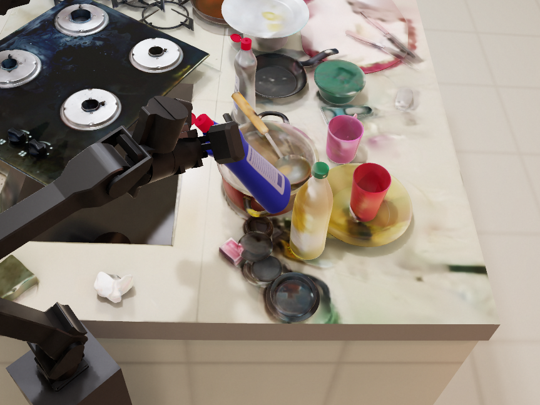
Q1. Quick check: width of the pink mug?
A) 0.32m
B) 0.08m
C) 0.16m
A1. B)

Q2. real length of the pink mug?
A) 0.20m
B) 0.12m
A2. B)

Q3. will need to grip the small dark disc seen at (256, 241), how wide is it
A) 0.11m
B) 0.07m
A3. B)

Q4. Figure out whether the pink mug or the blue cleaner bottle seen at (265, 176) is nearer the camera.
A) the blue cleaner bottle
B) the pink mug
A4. A)

